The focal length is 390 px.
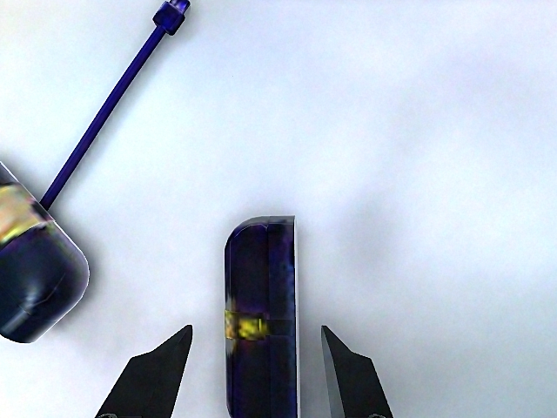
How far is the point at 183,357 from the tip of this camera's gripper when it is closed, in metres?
0.032

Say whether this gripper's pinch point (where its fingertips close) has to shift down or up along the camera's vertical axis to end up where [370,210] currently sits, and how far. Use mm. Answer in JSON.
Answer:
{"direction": "up", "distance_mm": 49}

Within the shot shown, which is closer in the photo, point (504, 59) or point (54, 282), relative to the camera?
point (54, 282)

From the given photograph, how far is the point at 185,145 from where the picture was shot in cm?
18.9

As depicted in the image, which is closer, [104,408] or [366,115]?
[104,408]

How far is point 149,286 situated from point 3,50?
0.138m

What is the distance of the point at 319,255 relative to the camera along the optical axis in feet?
0.609

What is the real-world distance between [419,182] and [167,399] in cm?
14.2

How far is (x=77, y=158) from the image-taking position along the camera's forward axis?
184 mm

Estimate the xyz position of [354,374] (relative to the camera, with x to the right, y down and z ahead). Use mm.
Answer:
(23, 50, 117)

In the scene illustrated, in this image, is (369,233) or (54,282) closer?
(54,282)

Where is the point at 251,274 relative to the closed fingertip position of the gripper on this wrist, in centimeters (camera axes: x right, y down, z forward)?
(-0.3, -2.1, 1.1)

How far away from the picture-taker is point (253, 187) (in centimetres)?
18.7

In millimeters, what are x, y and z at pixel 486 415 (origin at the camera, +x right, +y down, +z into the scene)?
(98, 98, 182)

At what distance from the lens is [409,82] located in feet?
0.621

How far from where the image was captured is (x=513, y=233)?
18.6 cm

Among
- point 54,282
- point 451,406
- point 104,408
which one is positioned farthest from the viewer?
point 451,406

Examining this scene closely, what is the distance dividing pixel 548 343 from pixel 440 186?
0.090 metres

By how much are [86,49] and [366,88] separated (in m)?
0.140

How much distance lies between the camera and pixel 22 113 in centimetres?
19.0

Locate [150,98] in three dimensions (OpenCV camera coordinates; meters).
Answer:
(-0.063, -0.054, 0.190)

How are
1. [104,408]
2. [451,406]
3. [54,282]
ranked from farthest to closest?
1. [451,406]
2. [54,282]
3. [104,408]

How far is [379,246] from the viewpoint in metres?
0.186

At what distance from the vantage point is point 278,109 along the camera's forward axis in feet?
0.620

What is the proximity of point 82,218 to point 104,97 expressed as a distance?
6.0 cm

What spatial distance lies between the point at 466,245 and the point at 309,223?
7.6cm

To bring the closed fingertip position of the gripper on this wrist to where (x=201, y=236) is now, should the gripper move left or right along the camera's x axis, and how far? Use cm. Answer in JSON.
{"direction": "left", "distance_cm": 2.8}
